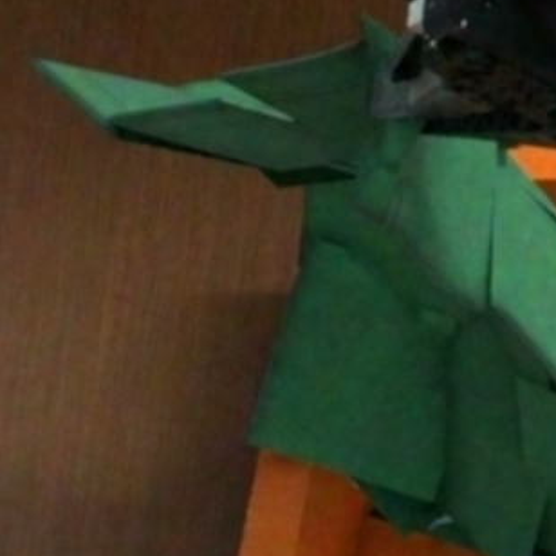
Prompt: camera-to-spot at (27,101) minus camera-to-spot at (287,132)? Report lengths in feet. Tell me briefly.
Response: 1.3 feet farther.

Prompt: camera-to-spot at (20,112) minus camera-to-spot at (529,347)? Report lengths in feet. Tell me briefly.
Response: 1.6 feet farther.

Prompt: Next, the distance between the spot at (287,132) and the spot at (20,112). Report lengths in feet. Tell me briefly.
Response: Somewhere around 1.4 feet.

